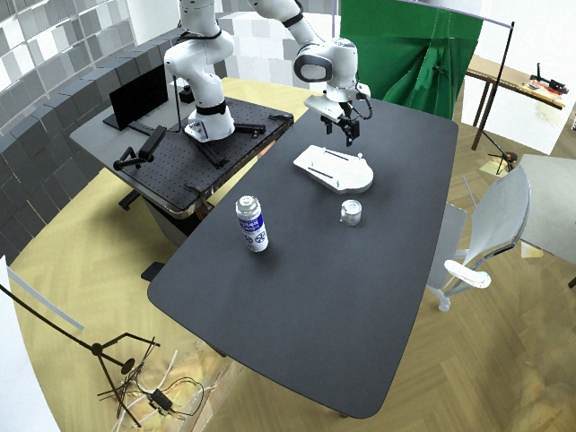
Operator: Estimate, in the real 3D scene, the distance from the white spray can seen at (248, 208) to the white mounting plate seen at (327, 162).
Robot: 1.4 feet
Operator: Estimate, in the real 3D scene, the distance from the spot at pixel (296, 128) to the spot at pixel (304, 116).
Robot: 0.4 feet
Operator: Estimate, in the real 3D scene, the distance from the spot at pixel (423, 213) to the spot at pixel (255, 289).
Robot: 1.8 feet
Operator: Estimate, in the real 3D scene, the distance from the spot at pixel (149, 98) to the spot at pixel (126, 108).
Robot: 0.5 feet
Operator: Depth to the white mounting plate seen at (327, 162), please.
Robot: 3.4 feet
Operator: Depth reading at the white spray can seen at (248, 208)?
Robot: 2.3 feet
